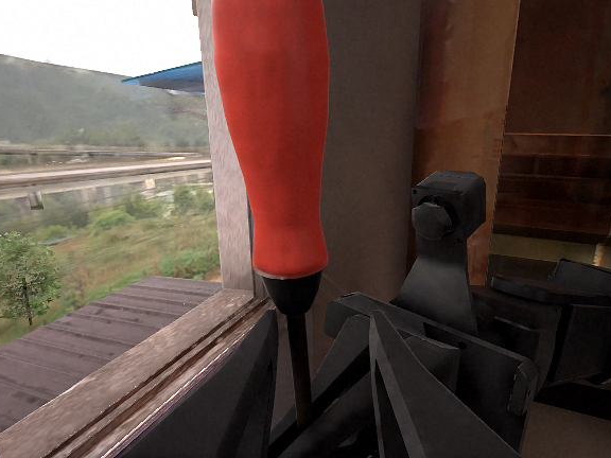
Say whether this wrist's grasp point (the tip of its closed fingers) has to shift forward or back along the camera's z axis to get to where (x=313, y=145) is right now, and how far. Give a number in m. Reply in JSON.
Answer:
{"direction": "back", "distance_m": 0.027}

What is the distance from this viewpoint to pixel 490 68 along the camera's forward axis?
2.906ft

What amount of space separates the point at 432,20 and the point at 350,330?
95.0cm

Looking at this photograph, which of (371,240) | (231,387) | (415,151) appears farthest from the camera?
(415,151)

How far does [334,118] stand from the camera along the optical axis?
1.763ft

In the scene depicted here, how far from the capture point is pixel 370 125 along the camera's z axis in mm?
681

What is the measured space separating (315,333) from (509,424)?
1.347 feet

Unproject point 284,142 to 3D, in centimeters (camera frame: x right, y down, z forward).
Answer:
(-0.5, -2.1, 9.6)

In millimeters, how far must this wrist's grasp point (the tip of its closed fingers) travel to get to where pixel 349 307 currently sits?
72

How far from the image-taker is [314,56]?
0.092 meters

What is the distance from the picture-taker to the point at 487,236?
0.988 meters

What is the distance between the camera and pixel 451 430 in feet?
0.227

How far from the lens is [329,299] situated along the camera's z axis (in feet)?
1.956

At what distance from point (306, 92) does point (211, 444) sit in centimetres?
7.5

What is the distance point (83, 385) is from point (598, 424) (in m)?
1.616

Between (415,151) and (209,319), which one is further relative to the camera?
(415,151)

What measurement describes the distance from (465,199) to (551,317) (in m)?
0.149

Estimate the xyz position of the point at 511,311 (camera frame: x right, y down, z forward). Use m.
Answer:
(0.125, 0.050, 0.234)

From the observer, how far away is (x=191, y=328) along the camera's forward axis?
1.614 ft

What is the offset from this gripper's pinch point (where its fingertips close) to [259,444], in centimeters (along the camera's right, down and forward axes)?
(-1.8, 2.6, -2.2)

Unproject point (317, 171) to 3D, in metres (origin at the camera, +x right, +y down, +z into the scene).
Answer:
(0.003, -0.015, 0.105)

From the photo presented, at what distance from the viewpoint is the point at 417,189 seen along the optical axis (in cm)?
17.9

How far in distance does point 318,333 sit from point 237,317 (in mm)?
131

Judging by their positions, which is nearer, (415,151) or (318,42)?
(318,42)

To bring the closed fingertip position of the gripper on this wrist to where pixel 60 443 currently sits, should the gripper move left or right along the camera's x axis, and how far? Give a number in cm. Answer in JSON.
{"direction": "left", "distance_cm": 19.6}

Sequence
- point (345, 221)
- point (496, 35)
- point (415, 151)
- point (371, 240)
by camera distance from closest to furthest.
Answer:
1. point (345, 221)
2. point (371, 240)
3. point (496, 35)
4. point (415, 151)
